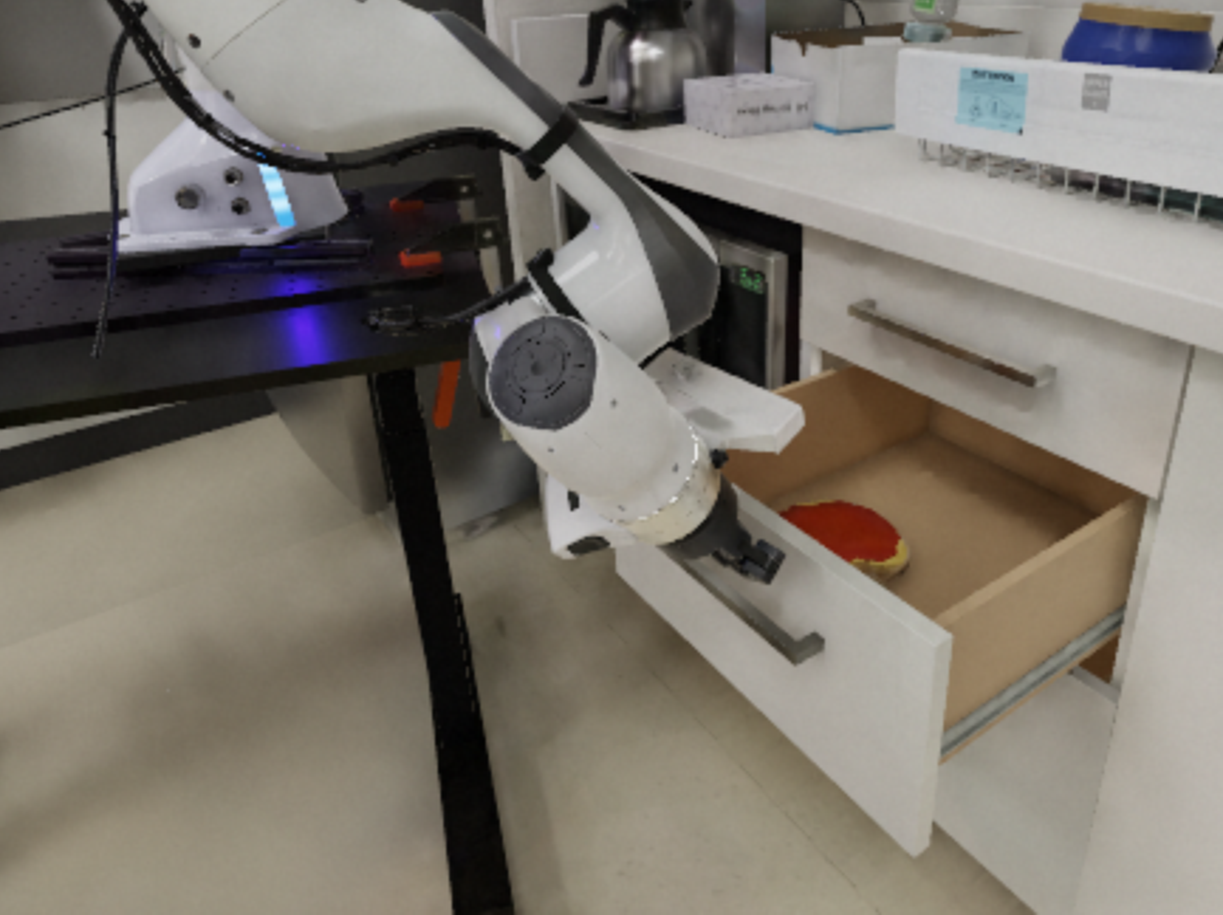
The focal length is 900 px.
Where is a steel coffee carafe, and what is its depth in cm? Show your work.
Position in the image: (662, 49)
Endpoints: (588, 53), (706, 53)
Apparent size = 706 - 588 = 118 px
True size ~ 18.7 cm
Depth = focal length * true size / apparent size = 900 * 18.7 / 118 = 142.6 cm
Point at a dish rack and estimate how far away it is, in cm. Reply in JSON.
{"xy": [1131, 117], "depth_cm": 83.9}
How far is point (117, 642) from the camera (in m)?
1.63
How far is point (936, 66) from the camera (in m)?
1.03
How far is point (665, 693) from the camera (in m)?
1.48
